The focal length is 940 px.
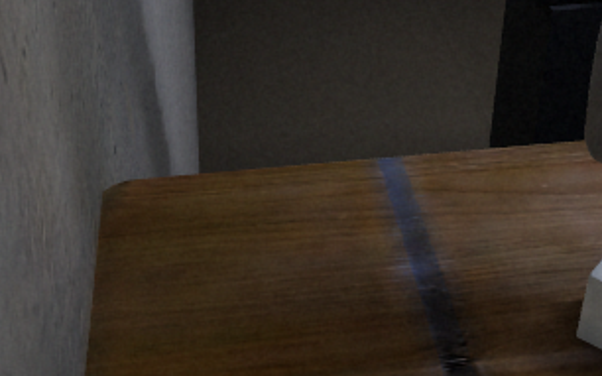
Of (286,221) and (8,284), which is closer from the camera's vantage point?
(8,284)

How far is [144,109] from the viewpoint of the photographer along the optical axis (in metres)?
1.092

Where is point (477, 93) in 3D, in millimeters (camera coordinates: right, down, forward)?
(454, -243, 2414)

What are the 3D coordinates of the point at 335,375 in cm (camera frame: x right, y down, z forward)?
(2.1, 11.3, 57.3)

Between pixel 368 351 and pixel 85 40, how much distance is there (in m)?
0.318

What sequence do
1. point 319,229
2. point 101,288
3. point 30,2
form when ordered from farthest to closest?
point 319,229, point 101,288, point 30,2

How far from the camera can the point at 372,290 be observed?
2.062 feet

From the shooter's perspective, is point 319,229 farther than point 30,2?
Yes

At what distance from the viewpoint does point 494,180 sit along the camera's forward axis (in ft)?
2.357

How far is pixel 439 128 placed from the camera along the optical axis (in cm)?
229.2

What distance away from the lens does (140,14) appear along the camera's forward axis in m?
1.160

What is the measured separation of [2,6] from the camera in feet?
1.525

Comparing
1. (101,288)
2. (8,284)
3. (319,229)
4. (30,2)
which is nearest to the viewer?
(8,284)

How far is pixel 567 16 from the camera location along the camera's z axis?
0.943 metres

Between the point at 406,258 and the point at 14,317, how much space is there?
29.9cm

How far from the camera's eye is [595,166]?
72.9 centimetres

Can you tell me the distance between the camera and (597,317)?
0.572 meters

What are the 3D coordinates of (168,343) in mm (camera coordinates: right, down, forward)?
(-83, 97, 597)

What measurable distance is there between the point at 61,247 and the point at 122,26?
459mm

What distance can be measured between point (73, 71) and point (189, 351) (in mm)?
206

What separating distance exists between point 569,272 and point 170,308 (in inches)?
10.57

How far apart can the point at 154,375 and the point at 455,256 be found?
21.9 centimetres

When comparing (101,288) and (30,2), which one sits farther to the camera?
(101,288)
